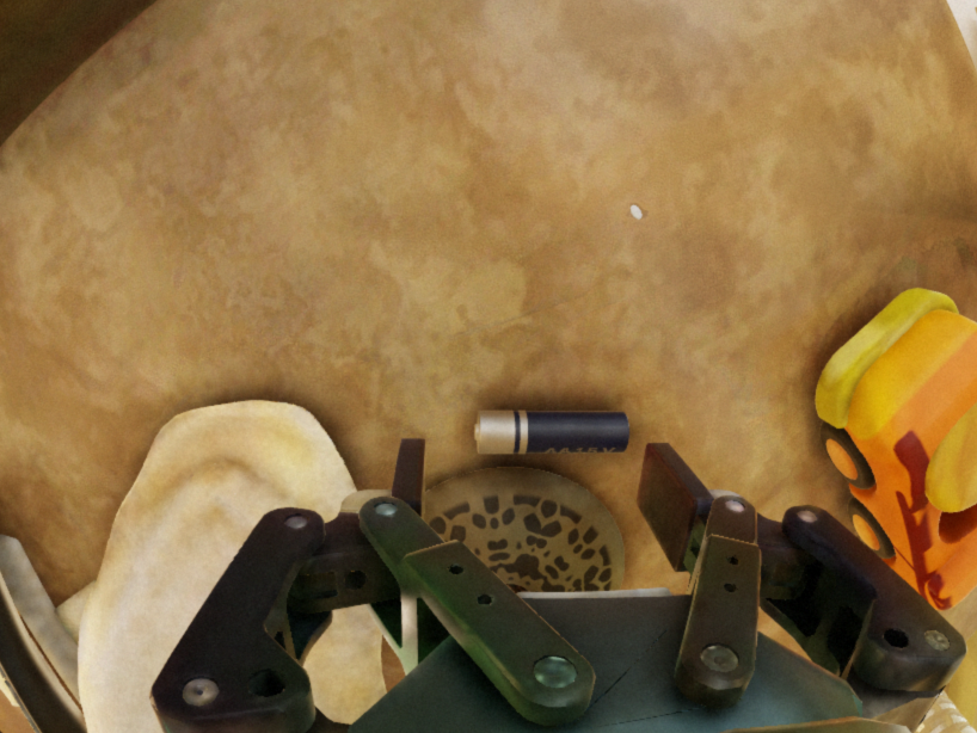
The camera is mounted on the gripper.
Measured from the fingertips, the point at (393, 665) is 11.9cm away.
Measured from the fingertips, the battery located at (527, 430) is 1.1cm away.
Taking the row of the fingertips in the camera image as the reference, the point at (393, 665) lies below it.
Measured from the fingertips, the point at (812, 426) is 12.1cm away.
